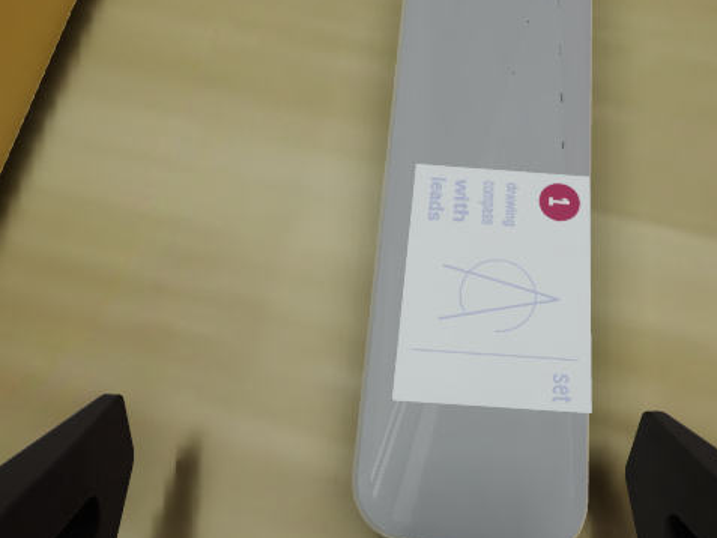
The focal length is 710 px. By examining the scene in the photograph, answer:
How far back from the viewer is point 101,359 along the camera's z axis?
0.154 m

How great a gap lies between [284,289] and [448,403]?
46 mm

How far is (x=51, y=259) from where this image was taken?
16.1 centimetres

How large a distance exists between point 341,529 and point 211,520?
0.087 feet

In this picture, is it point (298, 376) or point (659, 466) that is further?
point (298, 376)

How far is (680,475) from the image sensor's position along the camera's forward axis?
0.313 feet

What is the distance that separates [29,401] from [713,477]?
13.0cm

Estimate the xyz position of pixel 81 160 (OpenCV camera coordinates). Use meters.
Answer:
(-0.065, -0.026, 0.169)

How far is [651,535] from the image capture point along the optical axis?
0.104m

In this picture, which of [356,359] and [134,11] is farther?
[134,11]

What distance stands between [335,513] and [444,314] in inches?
1.81

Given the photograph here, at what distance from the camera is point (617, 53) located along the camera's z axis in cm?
17.5

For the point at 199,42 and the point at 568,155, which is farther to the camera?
the point at 199,42

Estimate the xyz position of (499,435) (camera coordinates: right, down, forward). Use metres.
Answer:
(0.026, 0.031, 0.132)

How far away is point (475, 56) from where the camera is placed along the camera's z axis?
156mm

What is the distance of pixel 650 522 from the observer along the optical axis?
10.5 centimetres

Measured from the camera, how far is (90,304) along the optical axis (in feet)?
0.519
